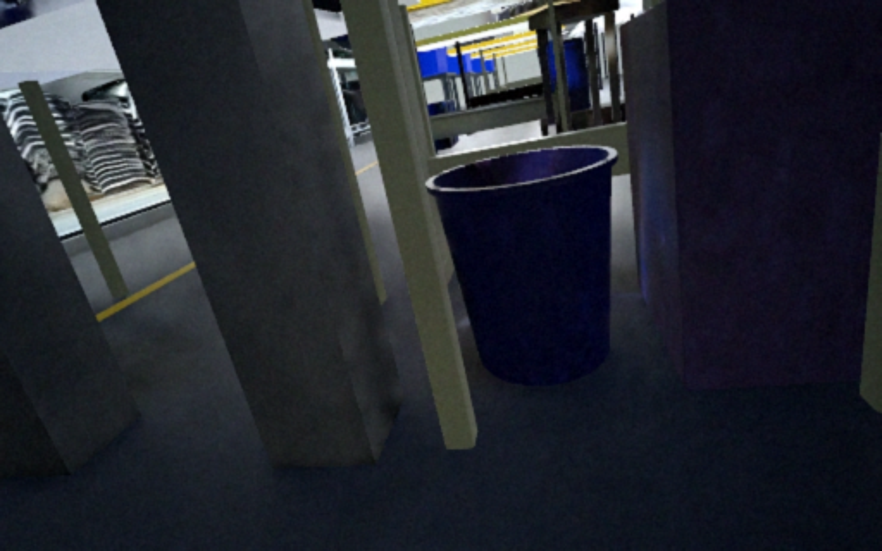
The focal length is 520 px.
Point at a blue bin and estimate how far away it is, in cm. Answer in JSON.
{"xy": [540, 210], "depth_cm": 60.0}
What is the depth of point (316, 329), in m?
0.57
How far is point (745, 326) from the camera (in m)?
0.59
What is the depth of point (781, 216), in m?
0.54
